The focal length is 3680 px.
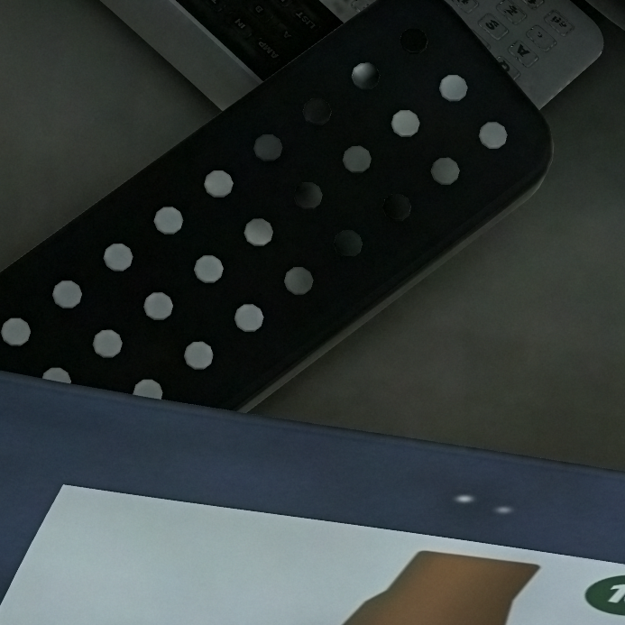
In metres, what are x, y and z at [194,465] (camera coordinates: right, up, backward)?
(-0.023, -0.029, -0.704)

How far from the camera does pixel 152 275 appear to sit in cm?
79.9

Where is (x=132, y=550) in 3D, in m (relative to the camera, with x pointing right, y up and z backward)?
(-0.036, -0.048, -0.739)

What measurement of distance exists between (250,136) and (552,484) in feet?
0.45

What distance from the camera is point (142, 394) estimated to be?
2.591 feet

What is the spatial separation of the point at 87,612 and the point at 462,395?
0.12m

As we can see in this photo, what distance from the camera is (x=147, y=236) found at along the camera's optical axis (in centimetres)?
80.2

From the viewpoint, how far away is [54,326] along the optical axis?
793mm

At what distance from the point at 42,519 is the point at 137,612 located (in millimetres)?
46

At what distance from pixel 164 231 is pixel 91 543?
92 mm

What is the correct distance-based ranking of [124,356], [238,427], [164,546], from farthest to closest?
[124,356] > [164,546] > [238,427]

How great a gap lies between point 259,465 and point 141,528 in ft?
0.12

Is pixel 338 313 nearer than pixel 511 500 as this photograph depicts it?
No

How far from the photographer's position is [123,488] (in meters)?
0.71

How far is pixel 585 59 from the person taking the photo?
88.4 cm

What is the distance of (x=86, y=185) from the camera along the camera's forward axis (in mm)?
844

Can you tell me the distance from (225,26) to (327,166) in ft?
0.17

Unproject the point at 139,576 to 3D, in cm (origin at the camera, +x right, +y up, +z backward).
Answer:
(-3.5, -5.4, -75.0)

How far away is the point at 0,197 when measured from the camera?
2.740 feet

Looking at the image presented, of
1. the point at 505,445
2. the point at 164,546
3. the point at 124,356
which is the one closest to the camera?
the point at 164,546

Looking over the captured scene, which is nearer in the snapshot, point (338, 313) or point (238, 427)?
point (238, 427)

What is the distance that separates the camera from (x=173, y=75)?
867mm

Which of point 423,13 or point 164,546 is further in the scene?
point 423,13
